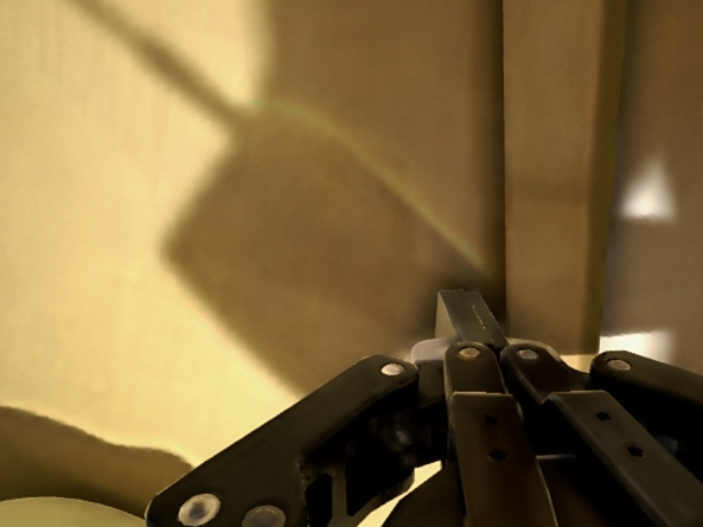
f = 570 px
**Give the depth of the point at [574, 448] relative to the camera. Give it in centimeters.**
I'd estimate 9.3 cm.

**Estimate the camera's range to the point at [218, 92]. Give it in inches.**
Its depth is about 6.6 in.

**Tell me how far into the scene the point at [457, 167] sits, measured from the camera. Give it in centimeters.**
About 15.8 cm.

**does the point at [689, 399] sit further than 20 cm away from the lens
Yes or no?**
No

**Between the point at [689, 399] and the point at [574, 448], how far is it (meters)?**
That's roughly 0.031 m.

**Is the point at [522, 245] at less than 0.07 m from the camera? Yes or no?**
No

